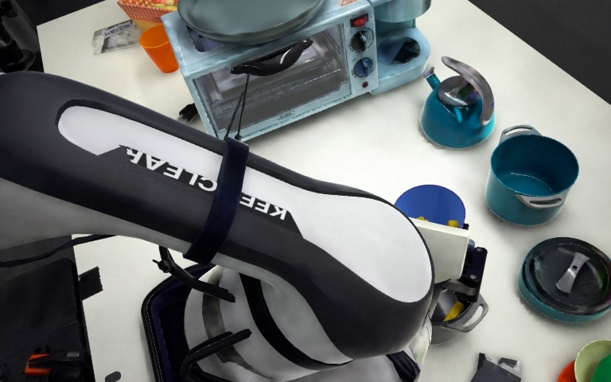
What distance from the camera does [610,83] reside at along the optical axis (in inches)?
57.13

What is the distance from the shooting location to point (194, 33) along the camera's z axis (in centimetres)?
85.6

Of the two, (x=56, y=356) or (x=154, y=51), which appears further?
(x=154, y=51)

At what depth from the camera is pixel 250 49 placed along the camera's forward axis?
30.53 inches

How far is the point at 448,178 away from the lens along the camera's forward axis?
816mm

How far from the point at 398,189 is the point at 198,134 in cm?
60.1

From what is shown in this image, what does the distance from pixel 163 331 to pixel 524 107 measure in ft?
2.28

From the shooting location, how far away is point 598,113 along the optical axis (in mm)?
847

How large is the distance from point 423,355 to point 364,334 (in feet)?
0.54

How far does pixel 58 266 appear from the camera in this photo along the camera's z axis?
2.928 feet

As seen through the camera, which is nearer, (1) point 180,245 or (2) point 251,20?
(1) point 180,245

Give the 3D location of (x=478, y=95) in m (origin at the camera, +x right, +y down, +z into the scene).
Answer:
(0.274, -0.151, 0.809)

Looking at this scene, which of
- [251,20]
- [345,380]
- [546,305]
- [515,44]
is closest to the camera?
[345,380]

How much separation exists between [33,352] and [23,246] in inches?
48.83

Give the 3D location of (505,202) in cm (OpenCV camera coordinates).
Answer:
(28.1, 1.6, 71.6)

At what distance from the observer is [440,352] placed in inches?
25.64

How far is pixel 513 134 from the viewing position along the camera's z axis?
0.74 m

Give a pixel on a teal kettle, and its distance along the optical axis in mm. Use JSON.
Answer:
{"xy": [477, 120], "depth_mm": 813}

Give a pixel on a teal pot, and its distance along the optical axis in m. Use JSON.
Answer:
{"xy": [531, 178], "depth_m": 0.788}
